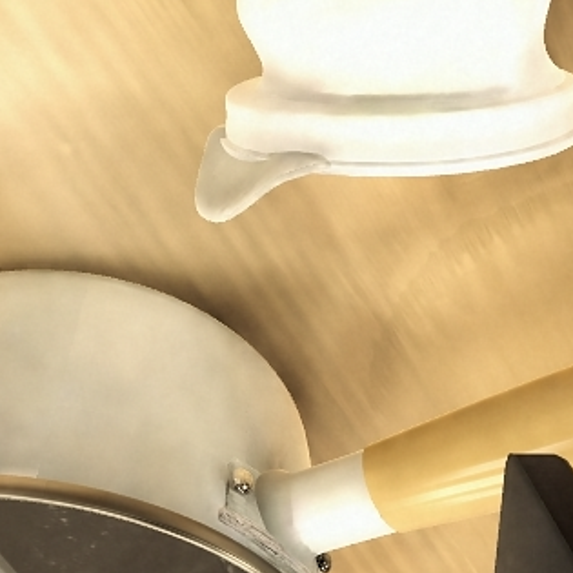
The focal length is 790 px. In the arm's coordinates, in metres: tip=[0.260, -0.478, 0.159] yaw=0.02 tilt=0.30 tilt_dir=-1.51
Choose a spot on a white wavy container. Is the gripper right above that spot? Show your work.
White wavy container: at (348, 42)
Where the gripper would land: (236, 118)
Error right in the image ≈ 0.019 m
Error up in the image ≈ 0.043 m
Image right, in the arm's axes = (cos(yaw), sin(yaw)) = (cos(0.02), sin(0.02)) = (1.000, 0.020)
Image up, in the arm's axes = (-sin(yaw), cos(yaw)) = (-0.020, 1.000)
Move = error right × image right + error up × image up = 0.019 × (1.000, 0.020) + 0.043 × (-0.020, 1.000) = (0.018, 0.043) m
Target = tip + move = (0.260, -0.478) + (0.018, 0.043) = (0.278, -0.435) m
Distance to move = √(0.018² + 0.043²) = 0.047 m
Lined up (within 0.02 m)? 0.047 ≥ 0.02, so no
